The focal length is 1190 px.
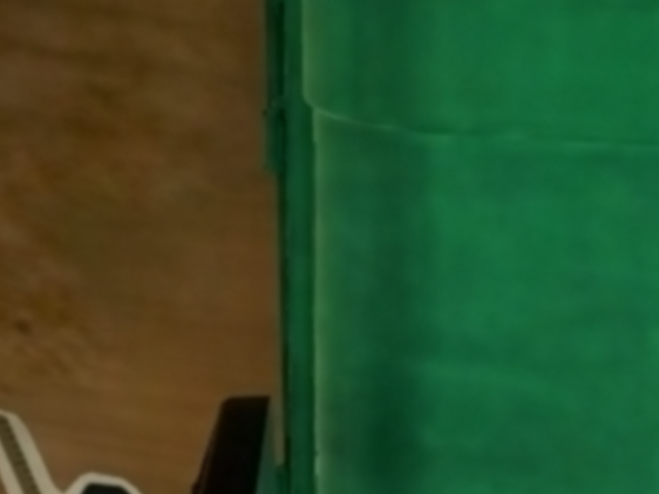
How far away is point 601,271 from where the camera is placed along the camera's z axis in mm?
138

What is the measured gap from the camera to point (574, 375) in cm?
14.2

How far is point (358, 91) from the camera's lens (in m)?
0.140

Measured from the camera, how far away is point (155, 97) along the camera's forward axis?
0.812 ft

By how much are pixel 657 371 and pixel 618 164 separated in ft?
0.084

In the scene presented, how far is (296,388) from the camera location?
0.182 m

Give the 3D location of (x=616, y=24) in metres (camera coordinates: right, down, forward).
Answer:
(0.031, -0.024, 0.129)

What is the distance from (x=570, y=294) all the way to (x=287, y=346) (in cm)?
6.1

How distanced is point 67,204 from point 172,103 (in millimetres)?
33

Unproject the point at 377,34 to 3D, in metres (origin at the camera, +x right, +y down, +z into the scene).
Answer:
(0.006, -0.024, 0.137)

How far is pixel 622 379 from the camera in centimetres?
14.1

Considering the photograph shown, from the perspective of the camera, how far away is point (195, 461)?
26.9 cm

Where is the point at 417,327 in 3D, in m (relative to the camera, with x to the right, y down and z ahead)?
(0.011, 0.010, 0.145)

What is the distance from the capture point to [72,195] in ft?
0.845

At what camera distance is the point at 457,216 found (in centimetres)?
14.0
